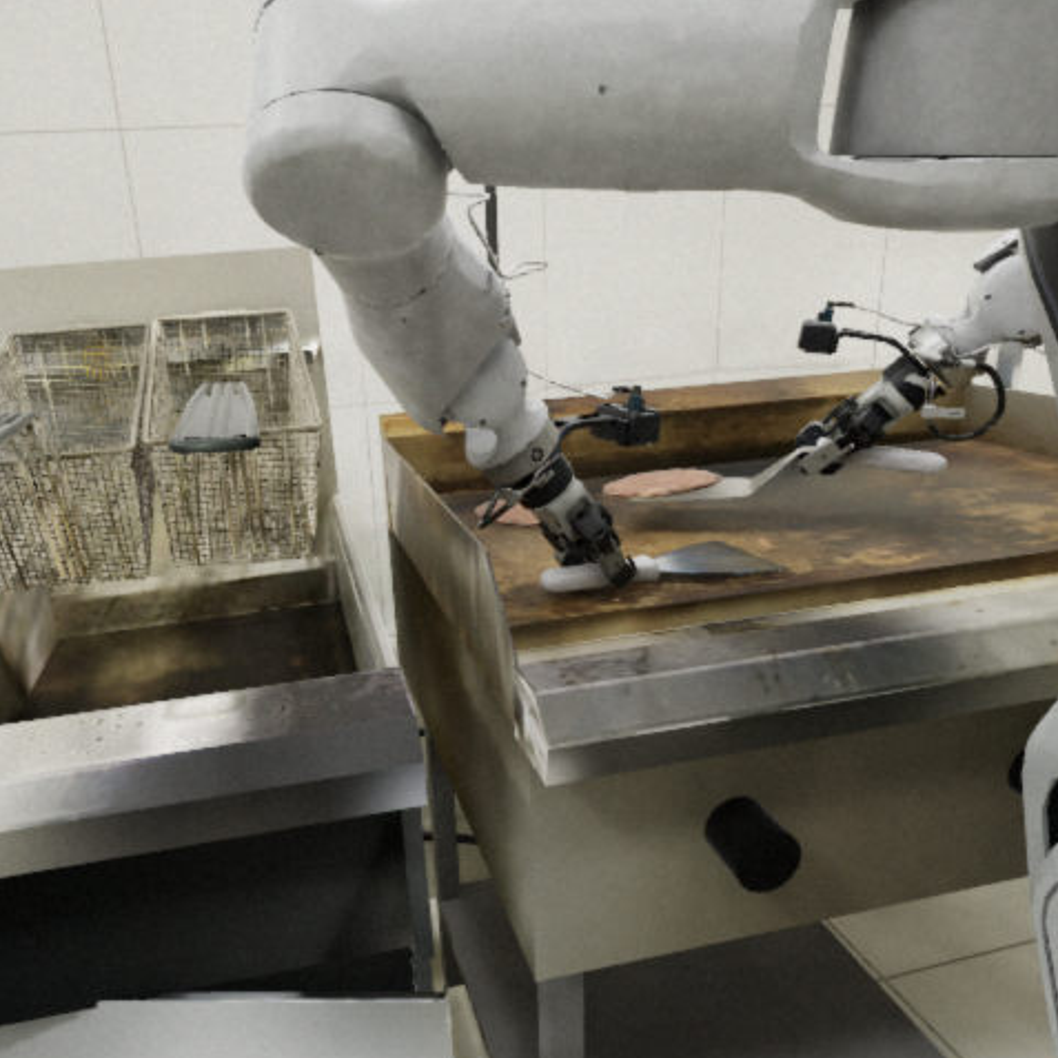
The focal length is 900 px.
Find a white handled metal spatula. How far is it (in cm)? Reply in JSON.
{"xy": [688, 557], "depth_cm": 91.8}
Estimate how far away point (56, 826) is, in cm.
56.9
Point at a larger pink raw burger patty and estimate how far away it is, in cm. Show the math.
Position in the image: (648, 484)
Edge pixels: (603, 491), (720, 476)
Size in the image = √((720 − 603)² + (491 − 476)²) = 118 px
True size ≈ 13.5 cm
Distance from the camera = focal length × true size / size in the image = 900 × 13.5 / 118 = 103.0 cm
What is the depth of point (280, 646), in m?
1.087
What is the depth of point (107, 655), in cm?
110.0
